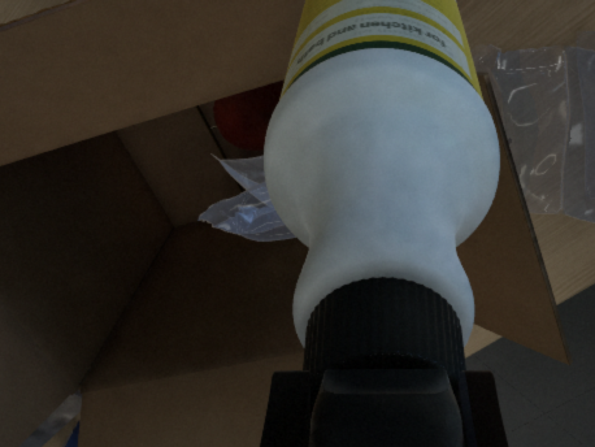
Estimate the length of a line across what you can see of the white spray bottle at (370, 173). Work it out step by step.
Real size ≈ 6.5 cm
Edge pixels: (265, 173), (498, 173)
Size in pixels = 498 - 265 = 233 px
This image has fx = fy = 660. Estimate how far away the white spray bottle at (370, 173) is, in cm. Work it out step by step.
Distance = focal length × real size / size in pixels = 660 × 6.5 / 233 = 18.4 cm
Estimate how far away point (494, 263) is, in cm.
39.9
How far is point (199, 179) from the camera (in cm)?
73.0
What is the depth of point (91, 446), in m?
0.54
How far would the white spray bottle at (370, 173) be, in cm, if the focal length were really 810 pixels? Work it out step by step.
Distance = focal length × real size / size in pixels = 810 × 6.5 / 233 = 22.6 cm
